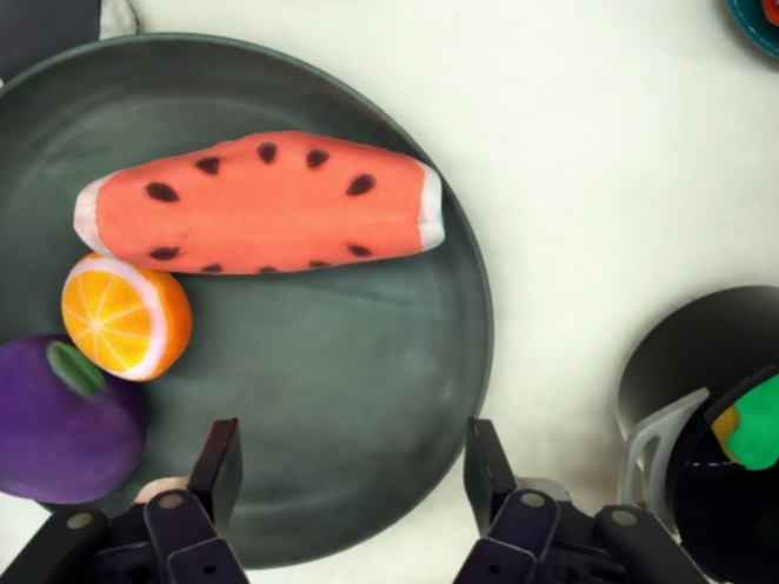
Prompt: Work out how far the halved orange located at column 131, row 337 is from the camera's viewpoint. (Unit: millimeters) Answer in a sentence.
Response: The camera is separated from the halved orange located at column 131, row 337 by 253 mm.

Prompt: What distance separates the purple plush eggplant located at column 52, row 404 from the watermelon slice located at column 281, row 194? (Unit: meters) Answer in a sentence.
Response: Taking depth into account, the purple plush eggplant located at column 52, row 404 and the watermelon slice located at column 281, row 194 are 0.130 m apart.

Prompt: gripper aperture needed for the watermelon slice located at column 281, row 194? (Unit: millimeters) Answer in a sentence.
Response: The watermelon slice located at column 281, row 194 is approximately 53 mm in width.

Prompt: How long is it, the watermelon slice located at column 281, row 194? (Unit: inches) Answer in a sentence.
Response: At its longest, the watermelon slice located at column 281, row 194 measures roughly 5.1 in.

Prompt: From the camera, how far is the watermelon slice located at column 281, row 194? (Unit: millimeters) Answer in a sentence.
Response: The watermelon slice located at column 281, row 194 has a depth from the camera of 224 mm.

